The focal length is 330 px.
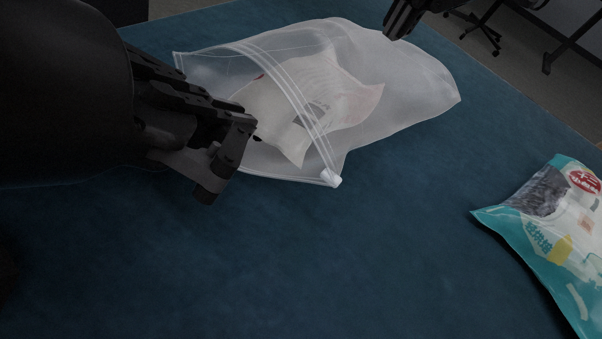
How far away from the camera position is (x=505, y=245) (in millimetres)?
318

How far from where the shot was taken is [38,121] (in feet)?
0.324

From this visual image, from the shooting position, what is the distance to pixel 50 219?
18.5 centimetres

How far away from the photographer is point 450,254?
0.283 metres

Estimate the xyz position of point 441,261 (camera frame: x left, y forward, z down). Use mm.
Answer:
(-117, 275, 77)

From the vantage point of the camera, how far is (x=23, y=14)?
0.094 metres

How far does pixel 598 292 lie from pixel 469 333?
0.125m

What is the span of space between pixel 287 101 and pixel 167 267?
159 mm

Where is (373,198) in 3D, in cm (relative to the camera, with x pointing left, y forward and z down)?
(-6.4, 29.0, 2.5)

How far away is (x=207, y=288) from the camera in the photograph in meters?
0.194

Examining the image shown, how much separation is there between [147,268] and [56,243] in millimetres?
49

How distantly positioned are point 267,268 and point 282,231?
0.029m

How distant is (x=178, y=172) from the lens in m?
0.233

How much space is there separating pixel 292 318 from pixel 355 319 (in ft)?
0.145

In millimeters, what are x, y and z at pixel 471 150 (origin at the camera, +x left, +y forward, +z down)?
(-207, 401, -23)

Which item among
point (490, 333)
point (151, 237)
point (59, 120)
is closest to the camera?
point (59, 120)

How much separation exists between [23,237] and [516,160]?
49.7 centimetres

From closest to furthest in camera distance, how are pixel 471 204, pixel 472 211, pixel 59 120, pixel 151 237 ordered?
1. pixel 59 120
2. pixel 151 237
3. pixel 472 211
4. pixel 471 204

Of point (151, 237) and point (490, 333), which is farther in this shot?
point (490, 333)

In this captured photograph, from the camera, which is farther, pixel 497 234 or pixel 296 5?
pixel 296 5

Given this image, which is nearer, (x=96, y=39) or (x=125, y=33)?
(x=96, y=39)

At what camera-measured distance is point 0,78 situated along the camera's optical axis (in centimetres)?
8.8

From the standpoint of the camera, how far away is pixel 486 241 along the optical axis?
0.310 meters
